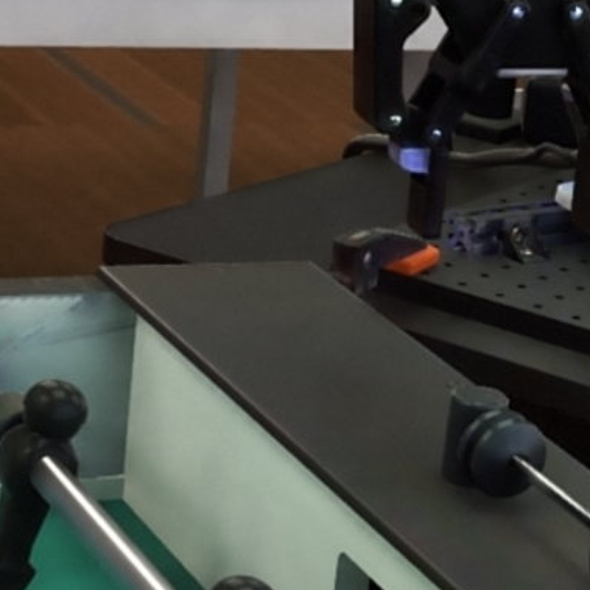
1. Find the distance between the score counter beads at (492, 453) and the camera.
Roughly 101 cm.
2. Estimate how far from the lens the foosball rod at (24, 452) is.
Roughly 111 cm.
3. Need depth of the surface at (517, 256) from the camera.
Roughly 155 cm.
4. From where the camera sits, does the surface at (352, 170) lie nearer than the surface at (550, 369)? Reply YES or NO.
NO.
5. In terms of distance from the camera, does the surface at (3, 561) exceed the surface at (349, 24)? Reply YES or NO.
NO.
6. nearer the camera? the surface at (145, 290) or the surface at (14, 16)
The surface at (145, 290).
